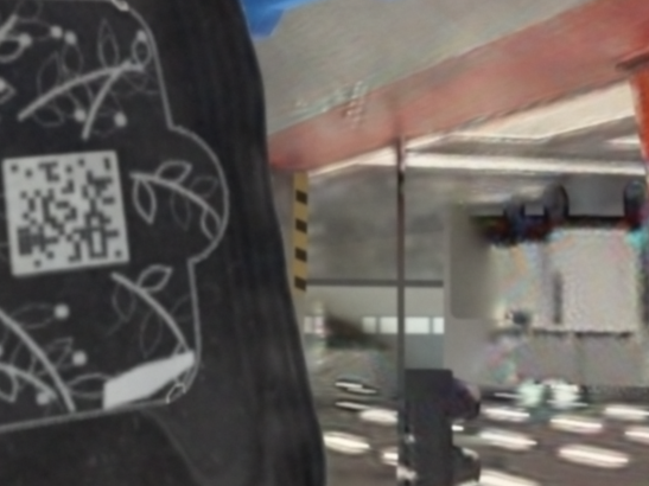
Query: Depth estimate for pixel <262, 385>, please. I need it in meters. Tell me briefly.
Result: Along the camera's viewing axis, pixel <262, 385> is 0.187 meters out.
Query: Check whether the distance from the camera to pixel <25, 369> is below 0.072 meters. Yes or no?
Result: No
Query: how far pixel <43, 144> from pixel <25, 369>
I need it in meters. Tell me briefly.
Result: The actual distance between pixel <43, 144> and pixel <25, 369> is close to 0.028 meters.
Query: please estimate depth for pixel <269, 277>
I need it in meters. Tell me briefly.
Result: From the viewpoint of this photo, pixel <269, 277> is 0.185 meters away.
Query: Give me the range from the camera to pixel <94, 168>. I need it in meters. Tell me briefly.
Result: The camera sees pixel <94, 168> at a depth of 0.172 meters.
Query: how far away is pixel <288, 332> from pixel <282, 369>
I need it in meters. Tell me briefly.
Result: The estimated distance from pixel <288, 332> to pixel <282, 369> is 0.005 meters.
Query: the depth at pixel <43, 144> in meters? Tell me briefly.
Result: The range from the camera to pixel <43, 144> is 0.169 meters.
